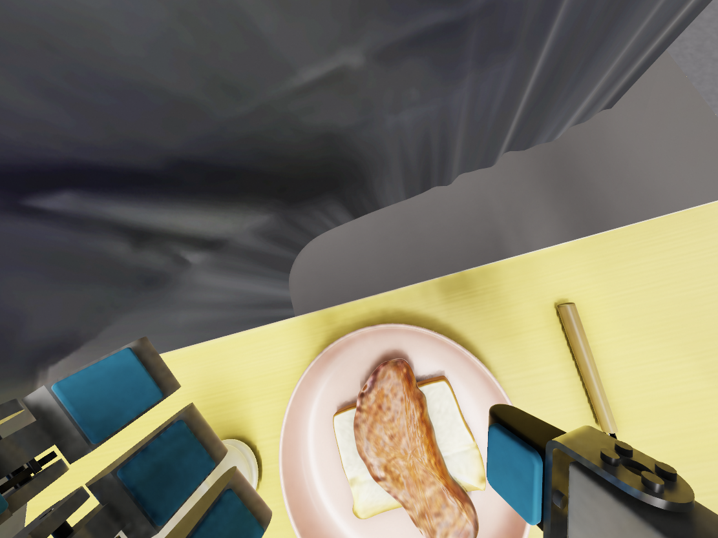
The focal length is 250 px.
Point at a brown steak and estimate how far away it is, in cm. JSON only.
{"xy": [432, 498], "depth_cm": 19.3}
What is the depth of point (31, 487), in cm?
6.6
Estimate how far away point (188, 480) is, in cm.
8.5
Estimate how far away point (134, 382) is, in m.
0.085
